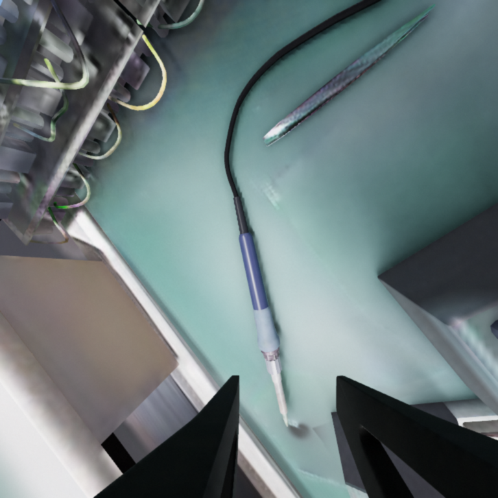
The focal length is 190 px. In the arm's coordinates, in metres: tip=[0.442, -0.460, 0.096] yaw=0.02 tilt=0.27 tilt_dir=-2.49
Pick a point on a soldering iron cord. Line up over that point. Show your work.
Soldering iron cord: pixel (332, 19)
Where the gripper would land: (289, 282)
Offset right in the picture ~ 0.024 m
Offset up in the picture ~ 0.216 m
Picture right, in the arm's axes = (cos(yaw), sin(yaw)) = (cos(0.02), sin(0.02)) = (1.000, 0.020)
Picture up, in the arm's axes = (-sin(yaw), cos(yaw)) = (-0.020, 1.000)
Move = offset right * picture right + offset up * picture up = 0.024 * (1.000, 0.020) + 0.216 * (-0.020, 1.000) = (0.020, 0.216) m
Target = tip + move = (0.442, -0.460) + (0.020, 0.216) = (0.462, -0.244) m
Length of the move = sqrt(0.020**2 + 0.216**2) = 0.217 m
Lined up already (within 0.02 m)? 0.217 >= 0.02, so no
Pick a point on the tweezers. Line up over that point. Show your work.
Tweezers: pixel (334, 83)
Where the gripper would land: (289, 282)
Offset right in the picture ~ 0.028 m
Offset up in the picture ~ 0.173 m
Picture right, in the arm's axes = (cos(yaw), sin(yaw)) = (cos(0.02), sin(0.02)) = (1.000, 0.020)
Picture up, in the arm's axes = (-sin(yaw), cos(yaw)) = (-0.020, 1.000)
Move = offset right * picture right + offset up * picture up = 0.028 * (1.000, 0.020) + 0.173 * (-0.020, 1.000) = (0.025, 0.174) m
Target = tip + move = (0.442, -0.460) + (0.025, 0.174) = (0.467, -0.286) m
Length of the move = sqrt(0.025**2 + 0.174**2) = 0.176 m
Lined up already (within 0.02 m)? 0.176 >= 0.02, so no
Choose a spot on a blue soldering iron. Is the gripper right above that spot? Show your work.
Blue soldering iron: pixel (268, 328)
Where the gripper would land: (289, 282)
Offset right in the picture ~ -0.020 m
Offset up in the picture ~ -0.042 m
Picture right, in the arm's axes = (cos(yaw), sin(yaw)) = (cos(0.02), sin(0.02)) = (1.000, 0.020)
Picture up, in the arm's axes = (-sin(yaw), cos(yaw)) = (-0.020, 1.000)
Move = offset right * picture right + offset up * picture up = -0.020 * (1.000, 0.020) + (-0.042) * (-0.020, 1.000) = (-0.019, -0.042) m
Target = tip + move = (0.442, -0.460) + (-0.019, -0.042) = (0.423, -0.502) m
Length of the move = sqrt((-0.019)**2 + (-0.042)**2) = 0.046 m
Lined up (within 0.02 m)? 0.046 >= 0.02, so no
